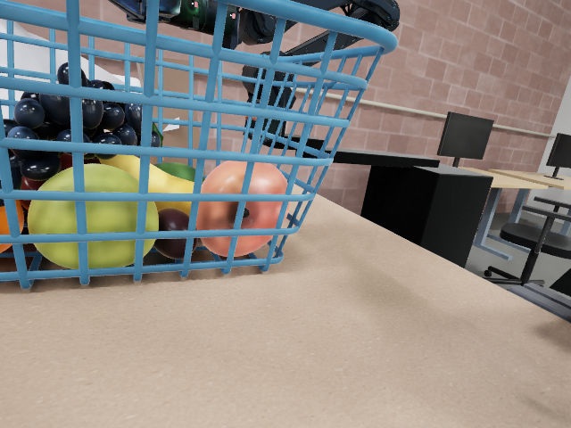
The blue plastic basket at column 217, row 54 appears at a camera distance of 17.7 centimetres.
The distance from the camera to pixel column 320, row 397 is 16.9 centimetres.
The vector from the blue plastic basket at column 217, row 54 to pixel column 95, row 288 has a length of 16.1 centimetres.
